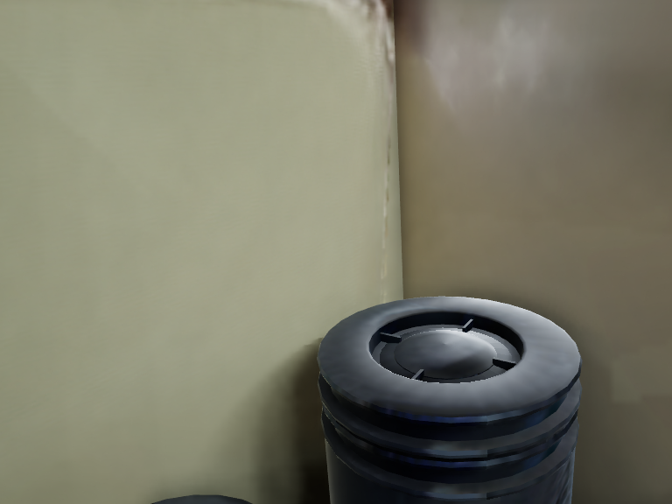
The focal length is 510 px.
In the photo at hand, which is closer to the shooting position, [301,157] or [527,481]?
[527,481]

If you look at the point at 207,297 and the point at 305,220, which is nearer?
the point at 207,297

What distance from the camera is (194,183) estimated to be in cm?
23.2

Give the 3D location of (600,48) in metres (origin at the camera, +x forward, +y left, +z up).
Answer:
(0.199, -0.107, 0.082)

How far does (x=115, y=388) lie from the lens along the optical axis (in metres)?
0.23

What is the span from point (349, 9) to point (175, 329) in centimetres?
18.0

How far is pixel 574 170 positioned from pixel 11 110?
0.729 ft

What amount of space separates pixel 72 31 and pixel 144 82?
0.03m

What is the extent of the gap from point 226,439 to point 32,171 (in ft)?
0.51

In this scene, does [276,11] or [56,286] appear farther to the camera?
[276,11]

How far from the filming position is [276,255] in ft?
0.86

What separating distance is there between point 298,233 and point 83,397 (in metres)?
0.12

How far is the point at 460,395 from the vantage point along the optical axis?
181mm

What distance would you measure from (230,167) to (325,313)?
99 millimetres

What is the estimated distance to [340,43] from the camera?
0.26 m

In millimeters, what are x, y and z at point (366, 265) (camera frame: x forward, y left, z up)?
(300, -18, -8)

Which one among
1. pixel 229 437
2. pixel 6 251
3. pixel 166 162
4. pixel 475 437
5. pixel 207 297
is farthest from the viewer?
pixel 229 437

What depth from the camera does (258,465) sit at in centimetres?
28.2

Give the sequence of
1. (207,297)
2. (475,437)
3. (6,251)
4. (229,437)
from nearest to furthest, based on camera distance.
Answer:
(475,437)
(6,251)
(207,297)
(229,437)

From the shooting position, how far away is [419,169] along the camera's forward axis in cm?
28.8

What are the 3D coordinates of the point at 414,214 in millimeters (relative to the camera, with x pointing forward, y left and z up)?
(300, -47, 22)

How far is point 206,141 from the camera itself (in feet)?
0.76

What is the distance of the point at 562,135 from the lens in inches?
8.63
